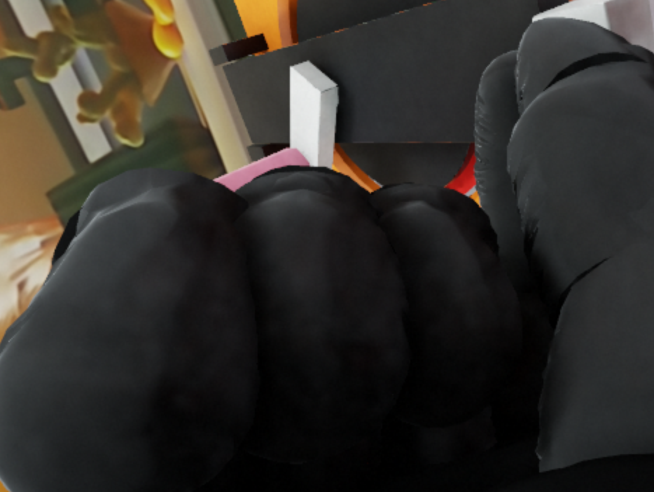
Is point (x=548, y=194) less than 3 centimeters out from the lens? no
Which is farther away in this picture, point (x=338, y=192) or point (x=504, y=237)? point (x=504, y=237)
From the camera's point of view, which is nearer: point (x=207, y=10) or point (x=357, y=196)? point (x=357, y=196)
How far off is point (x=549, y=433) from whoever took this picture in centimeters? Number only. 5.0
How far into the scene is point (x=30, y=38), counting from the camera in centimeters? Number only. 58.7
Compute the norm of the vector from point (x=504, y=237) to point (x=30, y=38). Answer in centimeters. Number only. 61.2
